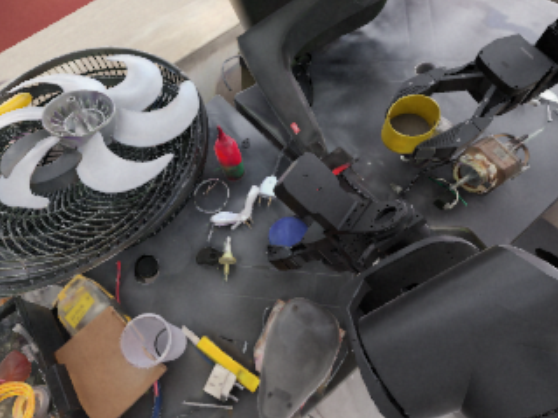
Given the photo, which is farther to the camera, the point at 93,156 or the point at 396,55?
the point at 396,55

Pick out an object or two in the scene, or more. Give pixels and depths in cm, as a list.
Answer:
- fan blades (111, 174): 44.1 cm

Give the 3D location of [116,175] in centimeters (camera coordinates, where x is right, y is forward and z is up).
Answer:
(-25.7, 43.9, 4.6)

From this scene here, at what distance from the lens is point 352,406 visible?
97.4 cm

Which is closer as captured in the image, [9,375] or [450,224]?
[9,375]

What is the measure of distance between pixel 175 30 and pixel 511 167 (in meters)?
0.773

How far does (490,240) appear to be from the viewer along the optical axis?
53.3 cm

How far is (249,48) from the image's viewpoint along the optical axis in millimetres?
563

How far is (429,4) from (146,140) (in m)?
0.730

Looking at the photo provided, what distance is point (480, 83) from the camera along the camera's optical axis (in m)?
0.475

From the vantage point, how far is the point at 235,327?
0.447 meters

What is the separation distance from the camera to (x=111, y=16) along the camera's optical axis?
2.642ft

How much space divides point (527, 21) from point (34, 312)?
113.4cm

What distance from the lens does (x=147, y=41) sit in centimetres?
76.1

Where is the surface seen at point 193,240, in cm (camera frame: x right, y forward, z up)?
(-16.3, 51.6, -6.3)

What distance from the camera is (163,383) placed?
0.402 m

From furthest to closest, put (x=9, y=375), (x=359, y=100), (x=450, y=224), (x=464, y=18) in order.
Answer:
(x=464, y=18) > (x=359, y=100) > (x=450, y=224) > (x=9, y=375)

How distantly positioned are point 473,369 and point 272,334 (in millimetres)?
200
